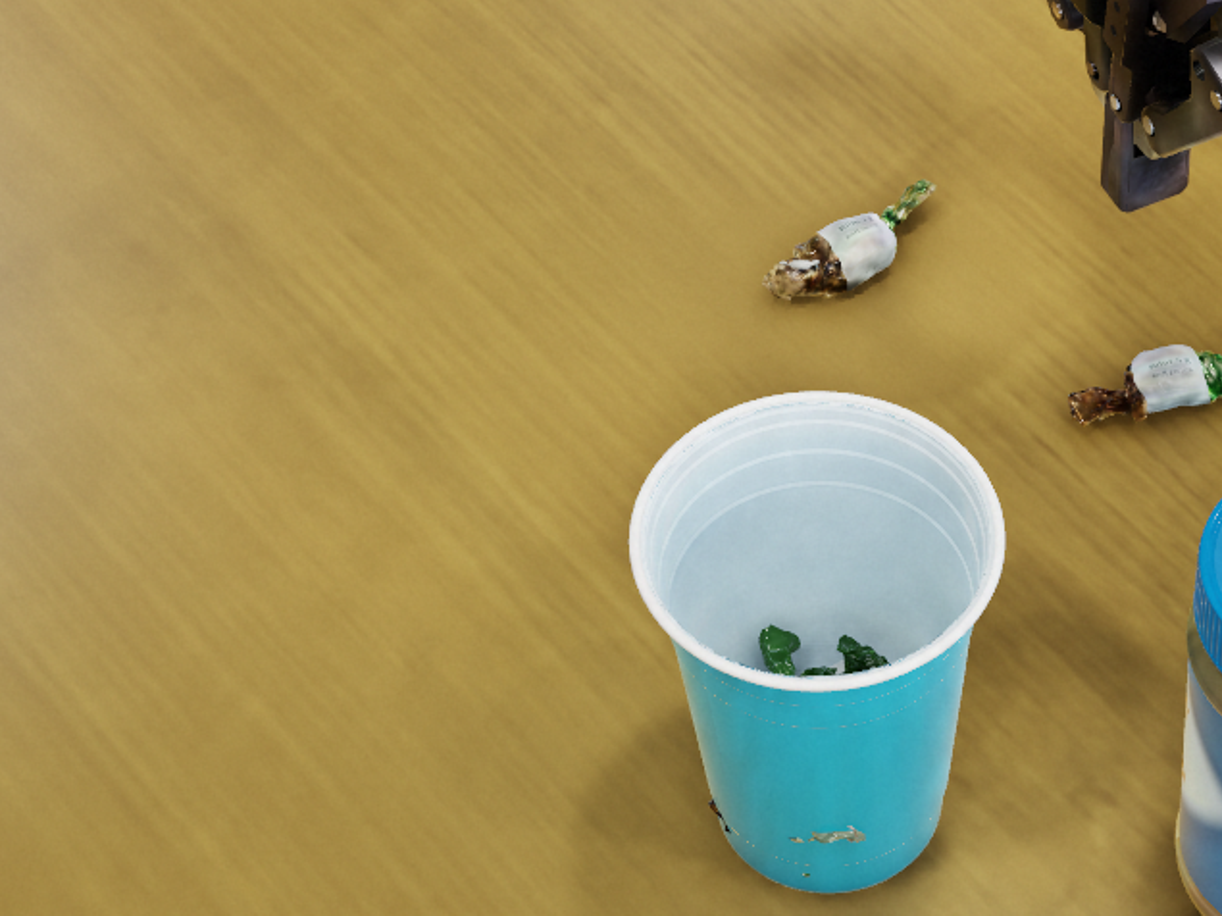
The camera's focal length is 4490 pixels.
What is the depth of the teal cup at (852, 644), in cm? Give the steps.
Actual size ≈ 13.3 cm
Edge pixels: (766, 396), (924, 848)
Size in the image = √((924 - 766)² + (848 - 396)²) = 479 px
Distance = focal length · actual size / size in the image = 4490 · 13.3 / 479 = 124.7 cm
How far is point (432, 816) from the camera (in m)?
1.233
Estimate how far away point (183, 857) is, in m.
1.225
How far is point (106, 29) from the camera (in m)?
1.443
